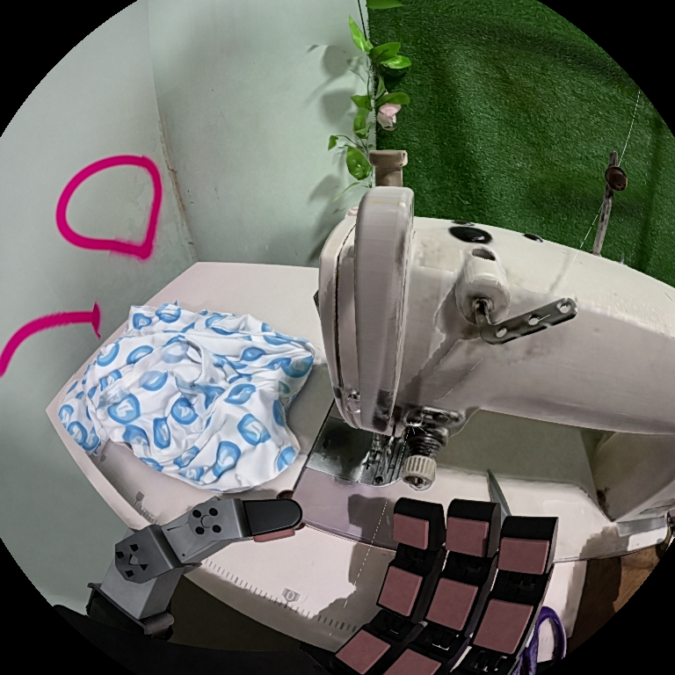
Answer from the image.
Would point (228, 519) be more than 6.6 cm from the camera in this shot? yes
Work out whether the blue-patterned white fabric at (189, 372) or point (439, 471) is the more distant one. blue-patterned white fabric at (189, 372)
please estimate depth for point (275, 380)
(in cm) 31.5
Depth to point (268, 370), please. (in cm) 33.6
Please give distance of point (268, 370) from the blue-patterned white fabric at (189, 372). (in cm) 10.2
